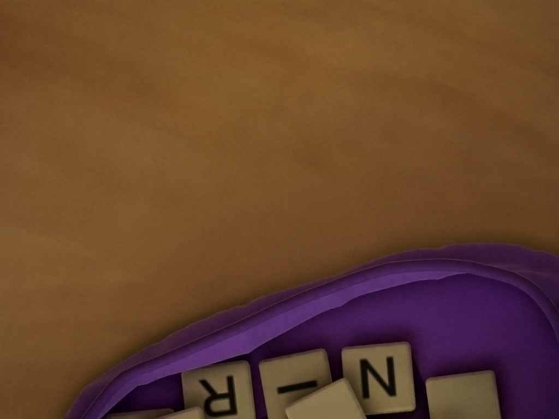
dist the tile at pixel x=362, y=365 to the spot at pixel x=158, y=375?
5.5 centimeters.
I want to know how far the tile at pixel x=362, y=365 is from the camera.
53.9 centimeters.
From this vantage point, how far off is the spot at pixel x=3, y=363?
57.9 centimeters.
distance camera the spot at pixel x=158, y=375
53.1 centimeters.
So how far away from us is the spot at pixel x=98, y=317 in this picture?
57.9 centimeters.
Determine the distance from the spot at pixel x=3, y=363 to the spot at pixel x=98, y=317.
3.1 centimeters.
